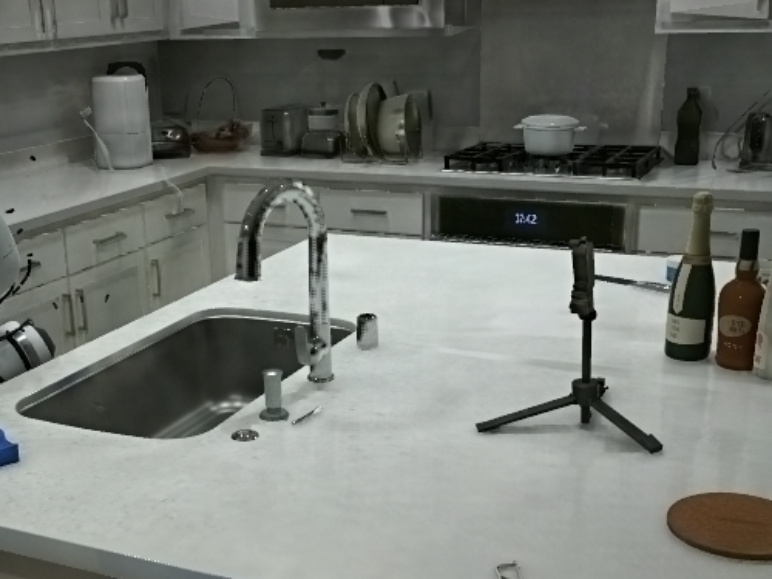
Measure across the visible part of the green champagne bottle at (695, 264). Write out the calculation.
Actual size ≈ 32.0 cm
Opposite edges: (686, 361), (702, 191)
Apparent size = sqrt((702 - 686)^2 + (361 - 191)^2) = 171 px
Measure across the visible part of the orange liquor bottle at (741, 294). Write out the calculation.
Actual size ≈ 26.3 cm
Opposite edges: (729, 370), (752, 228)
Apparent size = sqrt((752 - 729)^2 + (370 - 228)^2) = 144 px
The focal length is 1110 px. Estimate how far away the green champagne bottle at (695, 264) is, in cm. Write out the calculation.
Depth = focal length * actual size / apparent size = 1110 * 32.0 / 171 = 207.7 cm
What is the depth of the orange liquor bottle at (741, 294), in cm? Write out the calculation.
Depth = focal length * actual size / apparent size = 1110 * 26.3 / 144 = 202.7 cm
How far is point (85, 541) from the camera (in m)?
1.513
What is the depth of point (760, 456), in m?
1.702
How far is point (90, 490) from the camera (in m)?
1.667
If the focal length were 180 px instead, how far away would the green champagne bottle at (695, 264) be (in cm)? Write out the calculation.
Depth = focal length * actual size / apparent size = 180 * 32.0 / 171 = 33.7 cm
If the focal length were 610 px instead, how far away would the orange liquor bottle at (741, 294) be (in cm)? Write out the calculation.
Depth = focal length * actual size / apparent size = 610 * 26.3 / 144 = 111.4 cm
